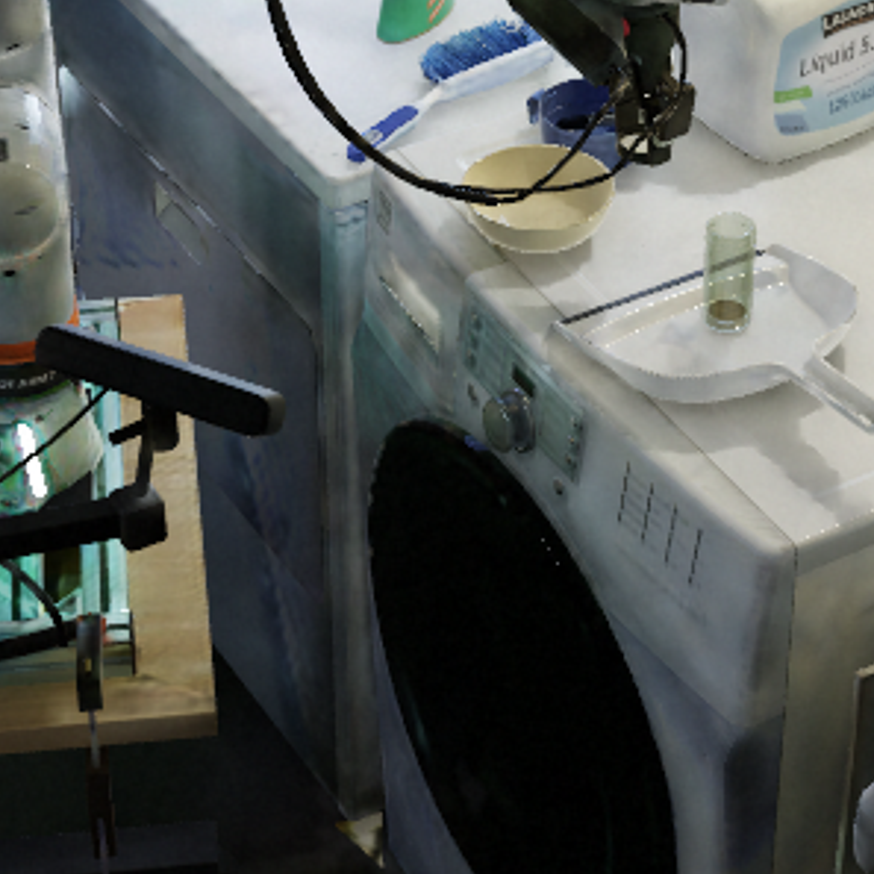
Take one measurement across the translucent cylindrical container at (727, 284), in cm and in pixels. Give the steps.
Physical span ~ 10.7 cm
Endpoints: (726, 332), (731, 212)
Span in pixels = sqrt((731 - 726)**2 + (332 - 212)**2) = 120 px
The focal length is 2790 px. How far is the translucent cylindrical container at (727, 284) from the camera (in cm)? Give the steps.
Depth = focal length * physical span / span in pixels = 2790 * 10.7 / 120 = 248.8 cm
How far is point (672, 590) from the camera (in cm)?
235.7
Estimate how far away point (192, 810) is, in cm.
340.1
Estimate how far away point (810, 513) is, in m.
2.282
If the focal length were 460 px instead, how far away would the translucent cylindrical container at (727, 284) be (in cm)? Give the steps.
Depth = focal length * physical span / span in pixels = 460 * 10.7 / 120 = 41.0 cm
